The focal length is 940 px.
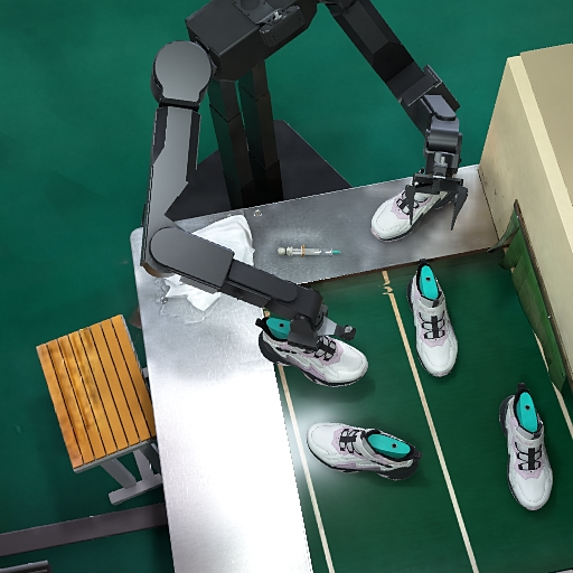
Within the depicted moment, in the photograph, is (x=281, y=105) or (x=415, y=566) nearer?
(x=415, y=566)

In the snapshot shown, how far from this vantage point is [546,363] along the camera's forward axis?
2.167 meters

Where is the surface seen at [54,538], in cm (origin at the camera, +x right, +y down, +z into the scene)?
(-71.0, 77.1, 288.1)

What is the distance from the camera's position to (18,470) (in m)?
2.991

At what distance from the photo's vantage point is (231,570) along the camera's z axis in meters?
2.076

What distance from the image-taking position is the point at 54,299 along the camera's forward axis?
3220 mm

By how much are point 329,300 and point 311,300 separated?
0.408 meters

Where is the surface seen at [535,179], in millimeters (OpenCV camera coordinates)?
(520, -223, 1969)

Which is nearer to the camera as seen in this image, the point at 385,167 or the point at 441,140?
the point at 441,140

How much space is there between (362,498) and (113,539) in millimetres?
1057

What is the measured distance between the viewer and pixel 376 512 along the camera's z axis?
214.2cm

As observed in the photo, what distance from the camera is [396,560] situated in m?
2.098

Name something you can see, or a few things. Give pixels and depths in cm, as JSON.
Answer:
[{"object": "white shoe", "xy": [322, 438], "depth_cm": 215.4}, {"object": "yellow stool", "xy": [101, 358], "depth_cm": 257.7}, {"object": "syringe", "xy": [290, 251], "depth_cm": 235.1}]

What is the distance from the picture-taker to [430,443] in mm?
2195

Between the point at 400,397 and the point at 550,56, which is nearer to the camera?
the point at 550,56

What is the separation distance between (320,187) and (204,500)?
1.255m

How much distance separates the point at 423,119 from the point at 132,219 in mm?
1534

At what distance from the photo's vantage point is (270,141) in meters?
2.588
